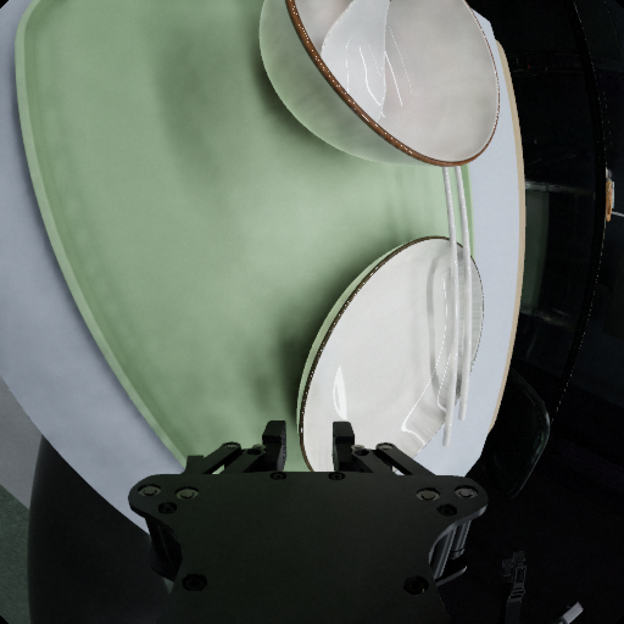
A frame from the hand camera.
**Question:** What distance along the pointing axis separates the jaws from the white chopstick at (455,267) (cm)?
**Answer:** The white chopstick at (455,267) is 4.0 cm ahead.

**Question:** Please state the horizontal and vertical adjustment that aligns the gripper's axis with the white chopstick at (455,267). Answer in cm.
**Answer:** Go 8.8 cm to the right and 8.5 cm up.

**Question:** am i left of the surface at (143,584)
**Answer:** nope

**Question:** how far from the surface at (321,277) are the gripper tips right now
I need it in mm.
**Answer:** approx 83 mm

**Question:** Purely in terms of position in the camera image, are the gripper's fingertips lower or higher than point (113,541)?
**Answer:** The gripper's fingertips are higher in the camera image.

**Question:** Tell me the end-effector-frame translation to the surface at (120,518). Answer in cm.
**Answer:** In the end effector's own frame, reaching the surface at (120,518) takes a move of 21.4 cm to the left, 17.3 cm down and 10.6 cm forward.

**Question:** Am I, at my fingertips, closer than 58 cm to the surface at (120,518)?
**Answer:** yep

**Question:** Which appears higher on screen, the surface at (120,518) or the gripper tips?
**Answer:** The gripper tips are higher in the photo.

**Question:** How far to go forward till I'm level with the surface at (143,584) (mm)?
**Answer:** The surface at (143,584) is 44 mm ahead.

